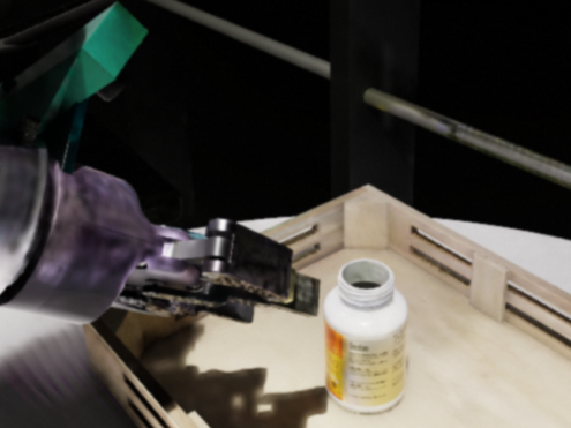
Exceeds 80mm in width: the white bottle seen at x=348, y=308?
A. Yes B. No
=> B
How long would the white bottle seen at x=348, y=308 be if I held it up to a ruler?
A. 166mm B. 434mm C. 102mm D. 268mm
=> C
